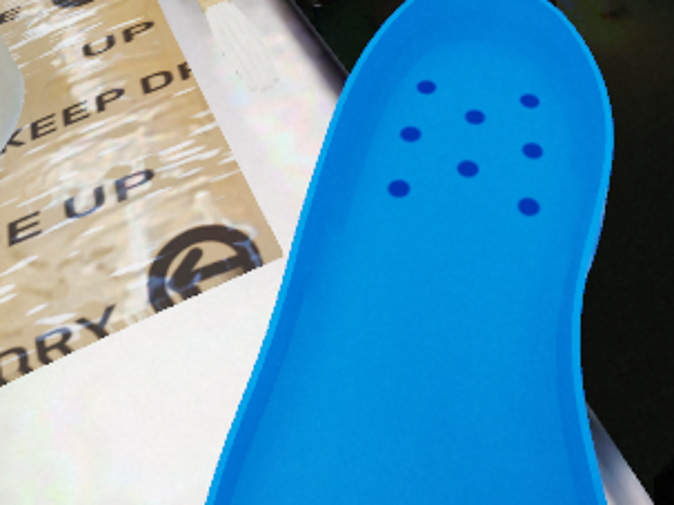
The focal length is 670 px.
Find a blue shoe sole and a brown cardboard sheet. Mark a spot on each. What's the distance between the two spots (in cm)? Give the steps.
Blue shoe sole: pixel (470, 152), depth: about 17.1 cm
Brown cardboard sheet: pixel (119, 134), depth: about 20.2 cm
Gap across the image: about 10.9 cm
Depth gap = 20.2 - 17.1 = 3.1 cm
Total distance = sqrt(gap across the image^2 + depth gap^2) = sqrt(10.9^2 + 3.1^2) = 11.3 cm
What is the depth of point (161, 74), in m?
0.21
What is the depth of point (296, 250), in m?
0.14
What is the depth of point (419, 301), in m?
0.15
